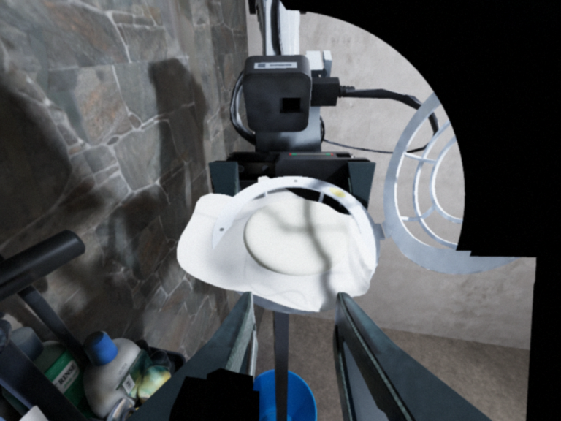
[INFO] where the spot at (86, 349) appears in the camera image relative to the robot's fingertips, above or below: below
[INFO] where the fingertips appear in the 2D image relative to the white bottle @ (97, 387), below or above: above
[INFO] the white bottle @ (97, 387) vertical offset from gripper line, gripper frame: down by 32.2 cm
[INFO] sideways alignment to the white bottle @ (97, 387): left by 27.3 cm
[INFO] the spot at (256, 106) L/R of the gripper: left
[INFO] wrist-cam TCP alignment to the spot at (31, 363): left by 28.8 cm and down by 20.8 cm
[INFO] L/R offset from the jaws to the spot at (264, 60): left by 1.5 cm
